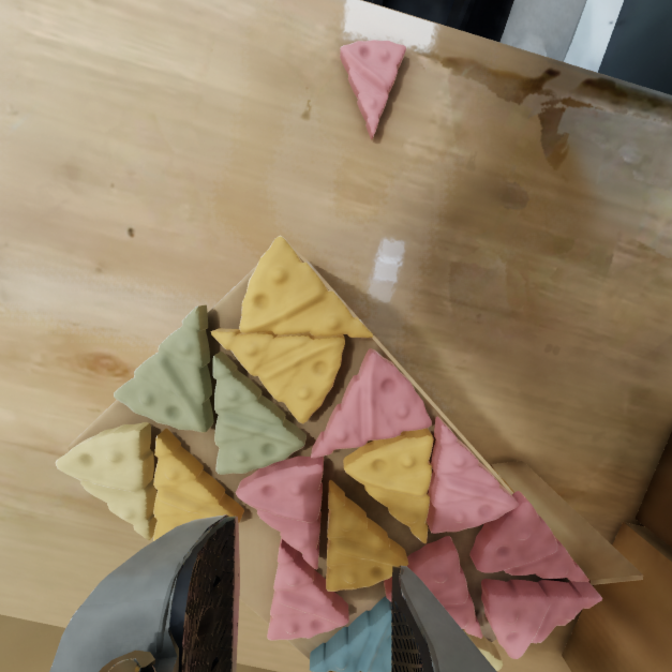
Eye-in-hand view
Which is the more distant of pixel 468,490 and pixel 591,617?
Pixel 591,617.

Quick one: pixel 363,420 or pixel 653,484, which is farther out from the camera?
Pixel 653,484.

How much distance separates the camera from pixel 498,568?
About 126 millimeters.

